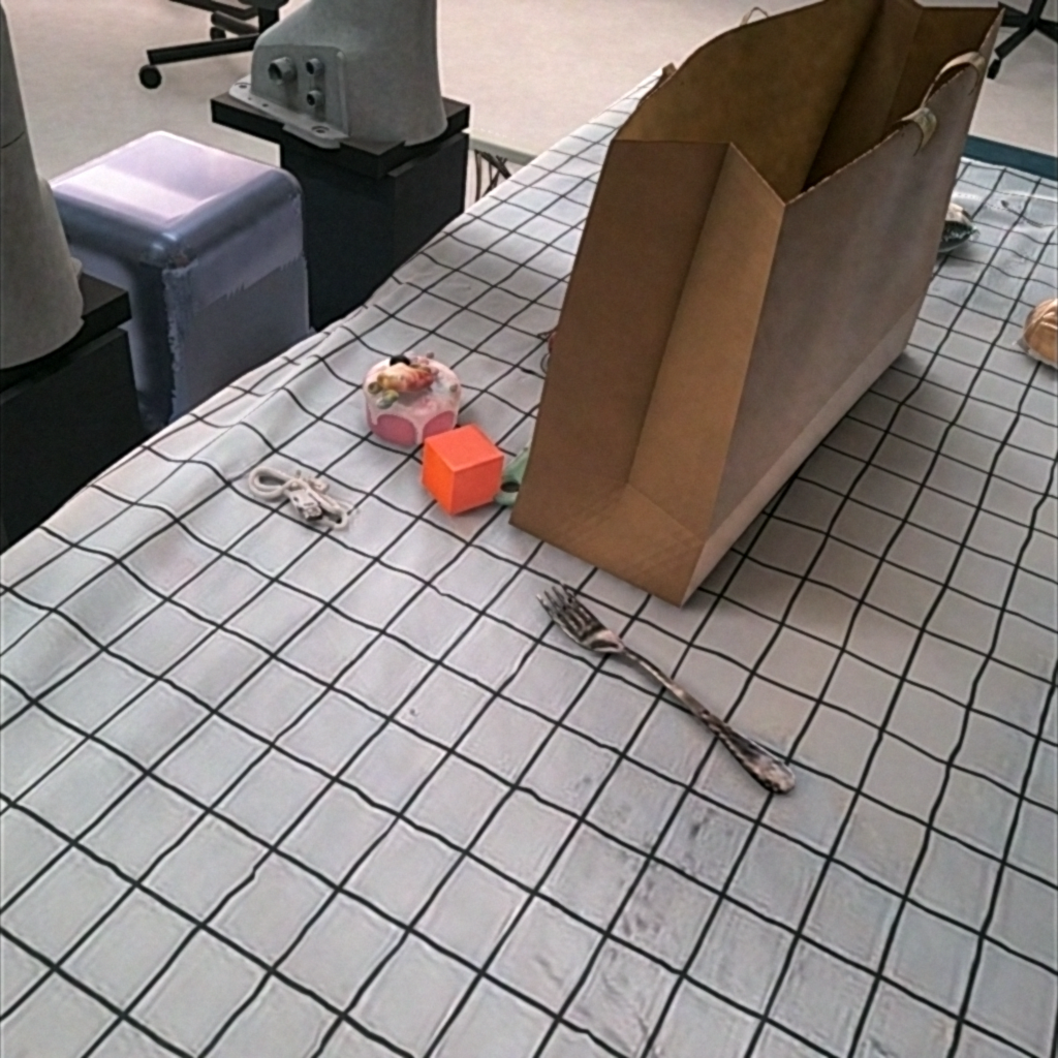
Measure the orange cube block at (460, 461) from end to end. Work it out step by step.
Actual size ≈ 5.1 cm
Opposite edges: (450, 430), (475, 506)
Size in pixels = √((475 - 450)² + (506 - 430)²) = 80 px
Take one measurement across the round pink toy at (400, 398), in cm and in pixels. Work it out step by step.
Actual size ≈ 6.4 cm
Opposite edges: (365, 403), (460, 392)
Size in pixels = √((460 - 365)² + (403 - 392)²) = 96 px
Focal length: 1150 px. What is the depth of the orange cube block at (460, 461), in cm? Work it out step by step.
Distance = focal length × actual size / size in pixels = 1150 × 5.1 / 80 = 73.3 cm
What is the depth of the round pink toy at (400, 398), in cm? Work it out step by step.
Distance = focal length × actual size / size in pixels = 1150 × 6.4 / 96 = 76.7 cm
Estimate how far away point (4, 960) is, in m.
0.488
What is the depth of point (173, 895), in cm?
51.8
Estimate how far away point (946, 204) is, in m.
0.873
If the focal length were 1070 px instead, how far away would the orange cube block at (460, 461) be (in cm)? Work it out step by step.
Distance = focal length × actual size / size in pixels = 1070 × 5.1 / 80 = 68.2 cm
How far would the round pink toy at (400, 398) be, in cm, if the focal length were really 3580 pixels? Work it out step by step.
Distance = focal length × actual size / size in pixels = 3580 × 6.4 / 96 = 238.7 cm
